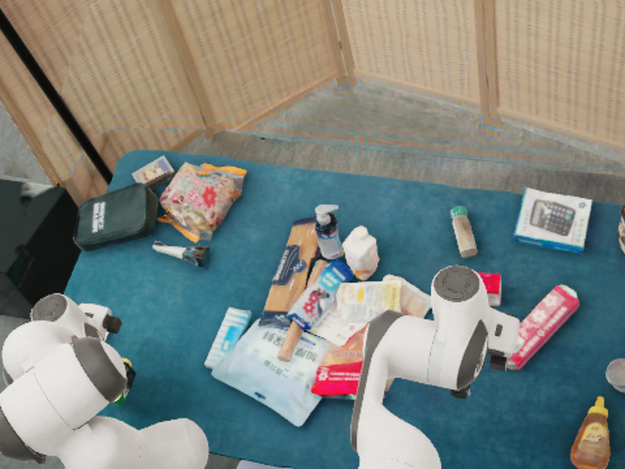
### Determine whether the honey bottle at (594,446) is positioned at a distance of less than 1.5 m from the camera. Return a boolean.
false

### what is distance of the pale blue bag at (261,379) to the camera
2.33 m

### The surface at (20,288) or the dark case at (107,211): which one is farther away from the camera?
the surface at (20,288)

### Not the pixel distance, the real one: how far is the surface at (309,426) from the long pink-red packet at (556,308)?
0.56 m

